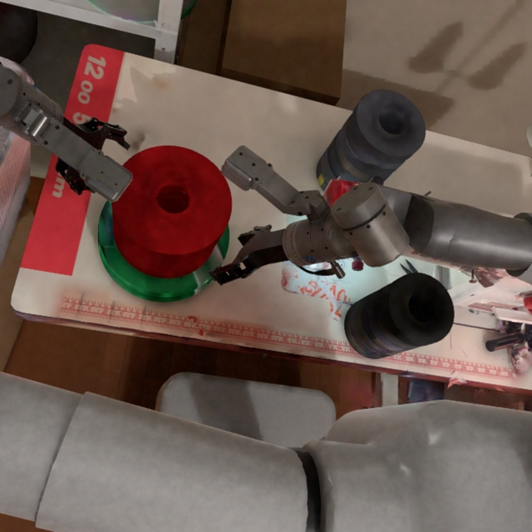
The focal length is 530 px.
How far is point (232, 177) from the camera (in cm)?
63.3
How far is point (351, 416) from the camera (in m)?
0.52
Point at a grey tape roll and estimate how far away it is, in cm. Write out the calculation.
Pixel: (366, 145)
Edge pixels: (344, 123), (393, 172)
Size in the image = sqrt((393 - 344)**2 + (172 - 123)**2) = 69 px
True size ~ 12.0 cm
Distance from the camera = focal length * true size / size in the image = 530 * 12.0 / 69 = 92.2 cm
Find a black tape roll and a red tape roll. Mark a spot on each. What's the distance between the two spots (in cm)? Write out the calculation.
Black tape roll: pixel (412, 313), depth ~ 89.0 cm
Red tape roll: pixel (169, 227), depth ~ 74.5 cm
Difference in the image plane ~ 40.6 cm
Depth difference = 89.0 - 74.5 = 14.5 cm
Distance = sqrt(difference in the image plane**2 + depth difference**2) = sqrt(40.6**2 + 14.5**2) = 43.1 cm
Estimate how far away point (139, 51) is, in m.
1.48
